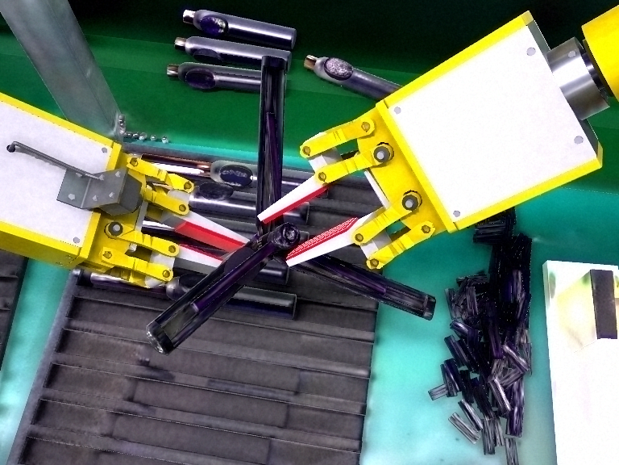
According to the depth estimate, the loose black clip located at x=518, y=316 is 0.651 m from the camera.
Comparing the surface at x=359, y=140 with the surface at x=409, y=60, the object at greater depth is the surface at x=409, y=60.
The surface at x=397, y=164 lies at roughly 0.383 m from the camera.
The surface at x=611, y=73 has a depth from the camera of 0.307 m.
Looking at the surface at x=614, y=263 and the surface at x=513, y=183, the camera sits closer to the surface at x=513, y=183.
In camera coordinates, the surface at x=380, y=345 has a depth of 0.656 m.
